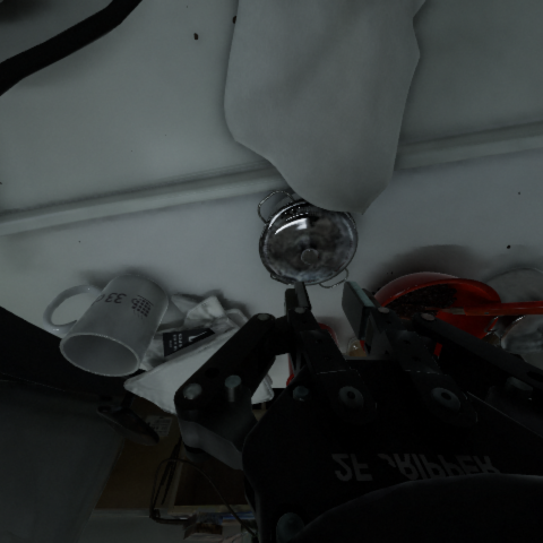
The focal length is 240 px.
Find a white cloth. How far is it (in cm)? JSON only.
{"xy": [321, 95], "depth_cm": 16.4}
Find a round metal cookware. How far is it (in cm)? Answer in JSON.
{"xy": [320, 253], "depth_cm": 23.9}
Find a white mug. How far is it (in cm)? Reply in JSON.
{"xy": [118, 327], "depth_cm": 25.5}
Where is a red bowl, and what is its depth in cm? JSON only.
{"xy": [475, 294], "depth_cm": 29.3}
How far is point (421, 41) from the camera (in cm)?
18.2
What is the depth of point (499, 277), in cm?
31.2
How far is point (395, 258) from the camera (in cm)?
30.5
